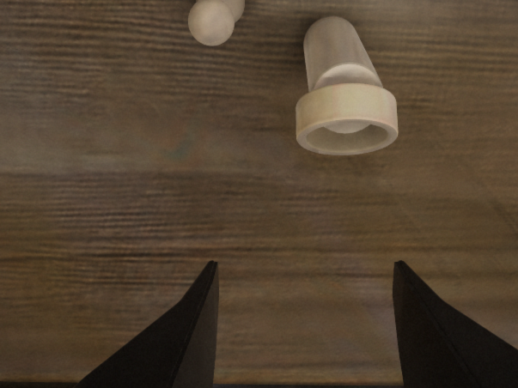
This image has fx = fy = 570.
Is the gripper currently to the right of the wooden ring, so that it must move left? Answer yes or no. -> no
I need the distance from the fingertips to the point at (128, 258). -> ~22 cm
Left or right of the claw is the point at (459, 90)? -> right
How far is the wooden ring from where the picture was taken? -> ~21 cm
